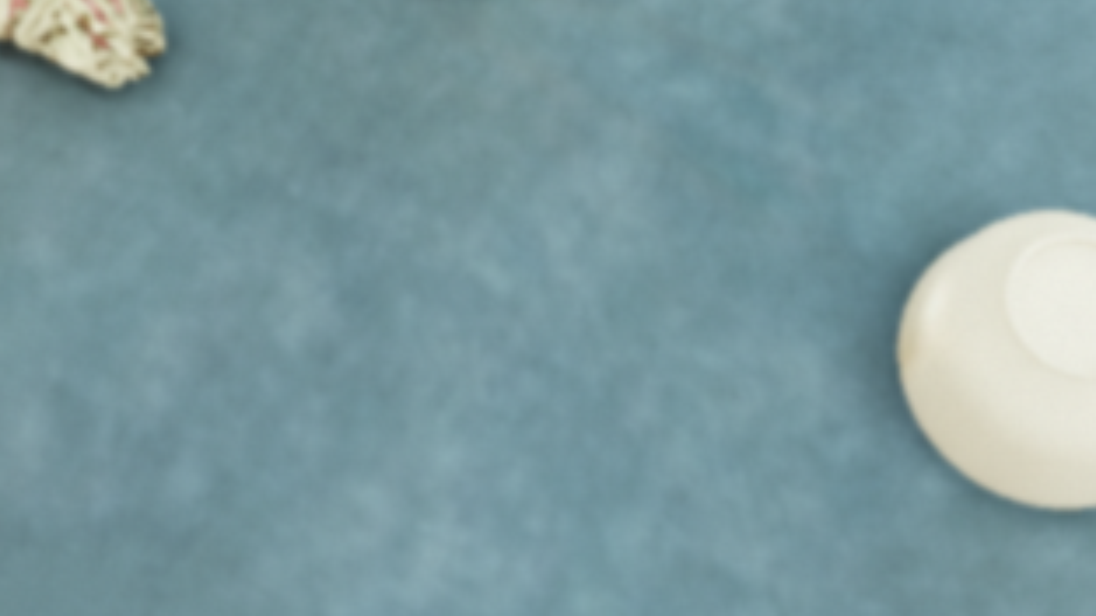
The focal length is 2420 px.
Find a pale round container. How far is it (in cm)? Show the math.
Pixel: (1045, 400)
Edges: (1050, 210), (1050, 506)
Size in pixels = 506 - 210 = 296 px
Physical size ≈ 10.7 cm
Distance from the camera = focal length · physical size / size in pixels = 2420 · 10.7 / 296 = 87.5 cm
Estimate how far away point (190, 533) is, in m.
0.855
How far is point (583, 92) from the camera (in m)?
0.955
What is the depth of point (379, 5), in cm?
97.0
